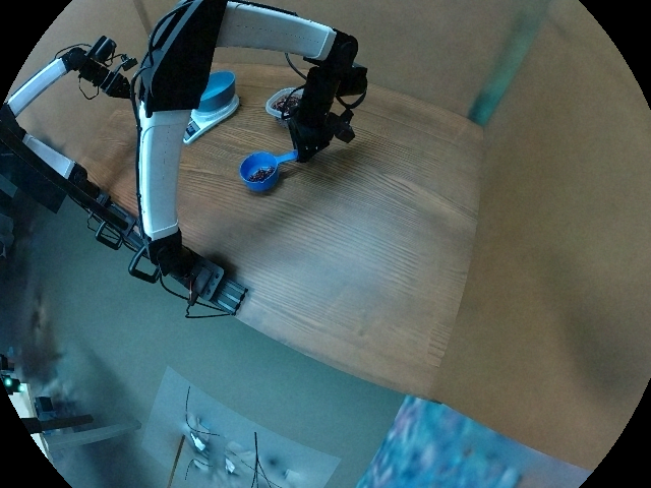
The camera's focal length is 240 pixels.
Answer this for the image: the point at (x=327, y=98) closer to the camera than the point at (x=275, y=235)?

yes

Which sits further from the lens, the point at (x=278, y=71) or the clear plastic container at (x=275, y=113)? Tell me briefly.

I think the point at (x=278, y=71).

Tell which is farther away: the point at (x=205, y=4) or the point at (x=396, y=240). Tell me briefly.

Looks like the point at (x=396, y=240).

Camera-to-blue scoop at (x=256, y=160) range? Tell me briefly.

Close to 21.0 inches.

